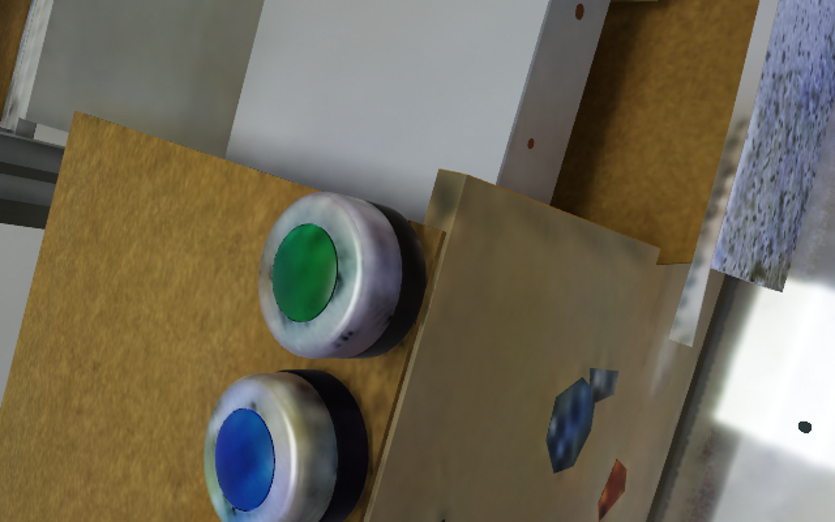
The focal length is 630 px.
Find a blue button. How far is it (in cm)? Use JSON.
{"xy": [311, 411], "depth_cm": 25.7}
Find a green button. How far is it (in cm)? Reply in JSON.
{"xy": [365, 324], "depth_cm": 24.2}
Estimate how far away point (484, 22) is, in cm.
39.8
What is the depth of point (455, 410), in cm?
29.9
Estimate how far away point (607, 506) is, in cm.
48.5
